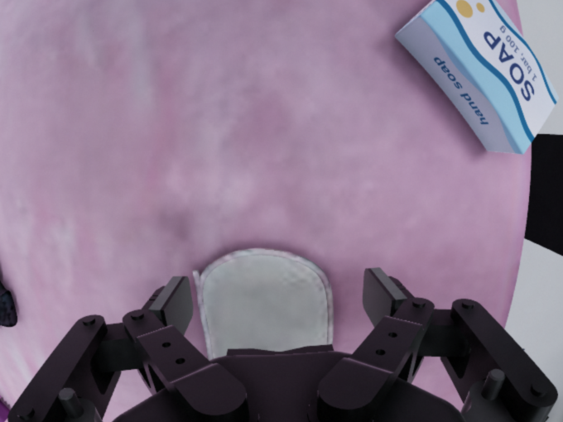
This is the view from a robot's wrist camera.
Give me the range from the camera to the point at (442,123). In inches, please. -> 6.5 inches
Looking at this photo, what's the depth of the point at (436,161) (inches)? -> 6.7 inches
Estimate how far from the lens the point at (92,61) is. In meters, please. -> 0.148 meters
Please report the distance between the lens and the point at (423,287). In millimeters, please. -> 188 millimeters
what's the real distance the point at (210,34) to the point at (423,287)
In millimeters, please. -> 207 millimeters
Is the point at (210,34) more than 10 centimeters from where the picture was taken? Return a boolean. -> true
